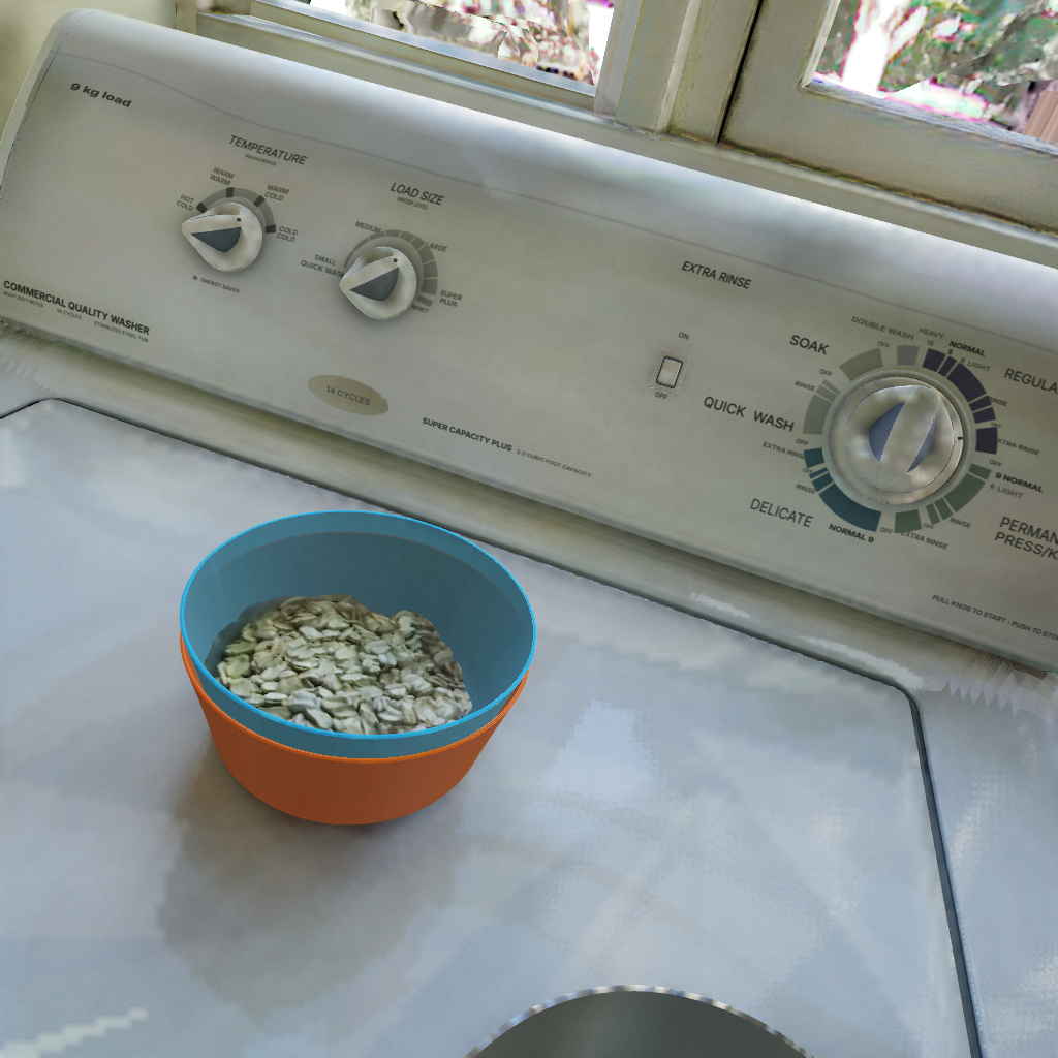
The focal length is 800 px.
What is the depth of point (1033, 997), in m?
0.28
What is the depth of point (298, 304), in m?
0.45
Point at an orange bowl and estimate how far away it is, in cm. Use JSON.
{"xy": [433, 775], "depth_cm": 25.4}
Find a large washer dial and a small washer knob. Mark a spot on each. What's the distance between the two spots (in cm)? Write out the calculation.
Large washer dial: pixel (909, 441), depth ≈ 38.8 cm
Small washer knob: pixel (229, 244), depth ≈ 44.9 cm
Difference across the image ≈ 37.1 cm
Depth difference = 44.9 − 38.8 = 6.1 cm
Total distance = √(difference across the image² + depth difference²) = √(37.1² + 6.1²) = 37.6 cm
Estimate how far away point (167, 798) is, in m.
0.26
